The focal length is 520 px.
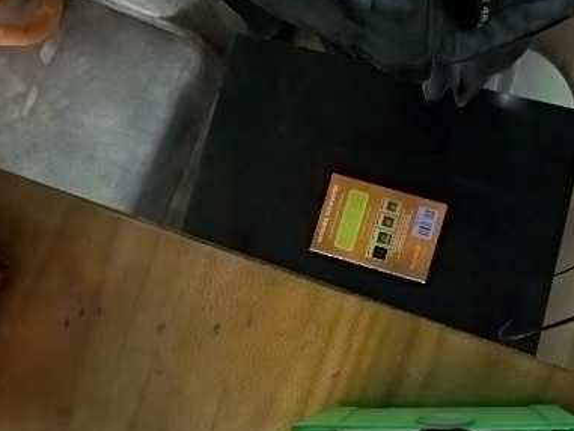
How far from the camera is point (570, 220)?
43.65 inches

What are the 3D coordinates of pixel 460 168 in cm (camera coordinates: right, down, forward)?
(28.6, -7.7, 81.5)

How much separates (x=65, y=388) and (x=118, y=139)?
747mm

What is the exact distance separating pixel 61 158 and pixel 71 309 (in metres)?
0.752

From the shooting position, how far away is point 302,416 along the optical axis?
0.294m

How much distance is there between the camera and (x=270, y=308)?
1.019 ft

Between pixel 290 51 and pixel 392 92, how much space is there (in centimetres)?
18.6

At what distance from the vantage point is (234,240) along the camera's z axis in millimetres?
903

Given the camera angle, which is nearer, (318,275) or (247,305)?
(247,305)

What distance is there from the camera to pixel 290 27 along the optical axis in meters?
1.401

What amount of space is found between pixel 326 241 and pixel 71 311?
541mm

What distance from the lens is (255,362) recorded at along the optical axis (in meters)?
0.307

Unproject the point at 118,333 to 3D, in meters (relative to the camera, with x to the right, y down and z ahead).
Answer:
(-0.090, 0.071, 0.334)

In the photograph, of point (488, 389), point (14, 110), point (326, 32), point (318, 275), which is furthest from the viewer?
point (14, 110)

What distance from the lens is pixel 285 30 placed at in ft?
4.603

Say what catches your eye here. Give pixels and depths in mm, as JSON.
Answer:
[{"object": "orange book", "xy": [389, 226], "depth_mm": 826}]

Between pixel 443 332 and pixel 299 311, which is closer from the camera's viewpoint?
pixel 443 332

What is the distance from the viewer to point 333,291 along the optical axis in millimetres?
302
